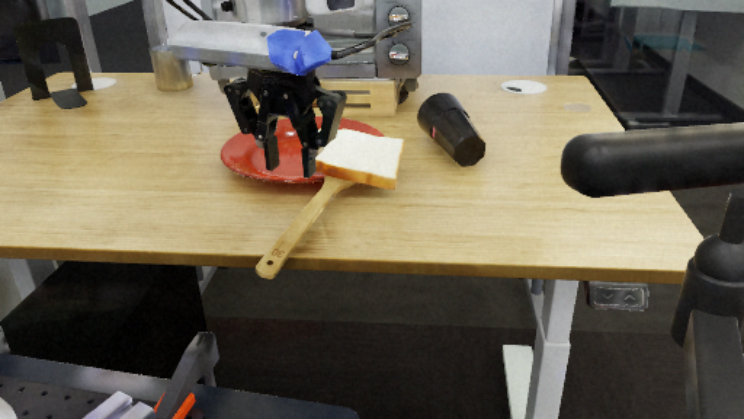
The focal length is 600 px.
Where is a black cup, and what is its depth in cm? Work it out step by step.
Location: (451, 127)
Edge pixels: (437, 145), (467, 115)
Span in the image = sqrt((467 - 437)**2 + (145 - 115)**2) = 42 px
True span ~ 6.5 cm
Distance from the camera = focal length * true span / span in the image = 600 * 6.5 / 42 = 92.9 cm
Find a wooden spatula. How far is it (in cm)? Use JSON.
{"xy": [279, 253], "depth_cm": 69.2}
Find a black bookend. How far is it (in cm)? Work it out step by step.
Location: (29, 42)
Edge pixels: (44, 20), (65, 109)
Span in the image = sqrt((65 - 44)**2 + (109 - 20)**2) = 91 px
True span ~ 17.7 cm
Distance from the camera = focal length * true span / span in the image = 600 * 17.7 / 91 = 116.7 cm
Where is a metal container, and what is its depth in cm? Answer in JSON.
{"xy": [175, 73], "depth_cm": 125.2}
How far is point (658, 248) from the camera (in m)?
0.701
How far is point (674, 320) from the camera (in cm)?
35.0
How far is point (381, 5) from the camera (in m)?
1.034
